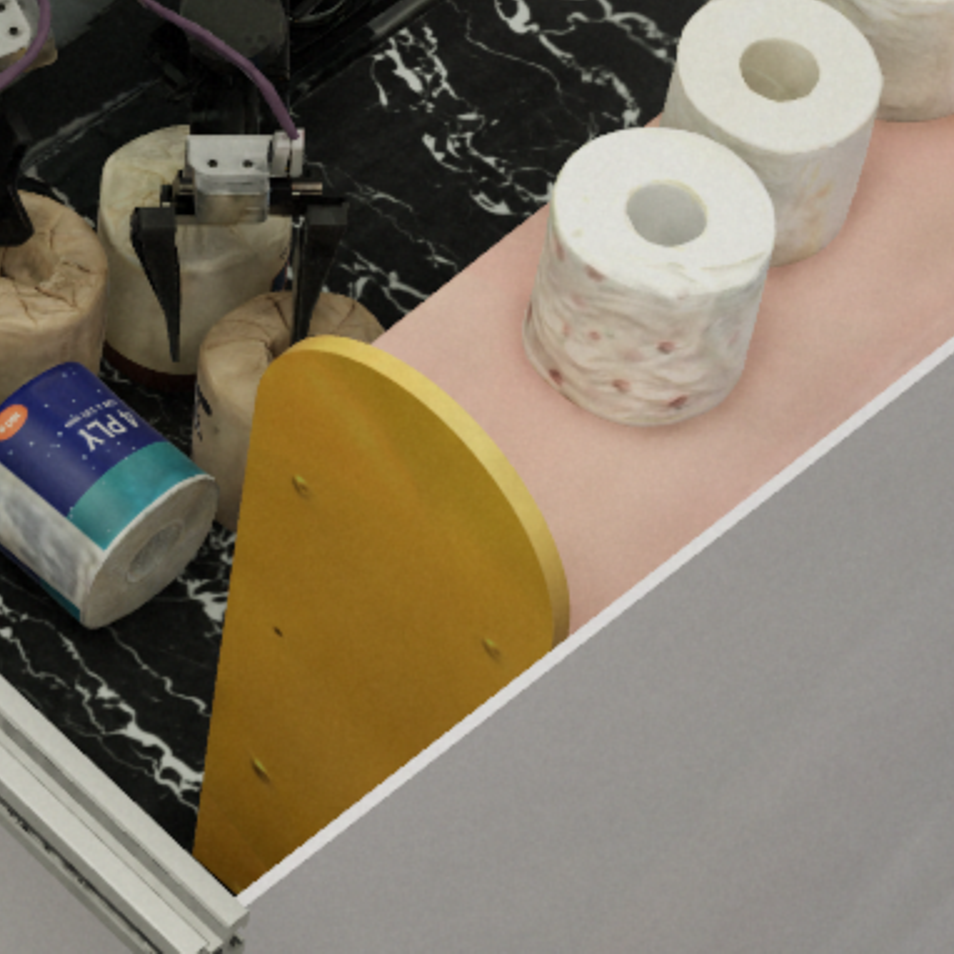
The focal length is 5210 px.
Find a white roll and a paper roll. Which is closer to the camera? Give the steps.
White roll: pixel (628, 223), depth ≈ 256.9 cm
Paper roll: pixel (73, 513), depth ≈ 294.1 cm
Depths: 256.9 < 294.1
Closer to the camera: white roll
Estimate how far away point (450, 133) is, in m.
3.249
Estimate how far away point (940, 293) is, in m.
2.688
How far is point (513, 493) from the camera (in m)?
2.448
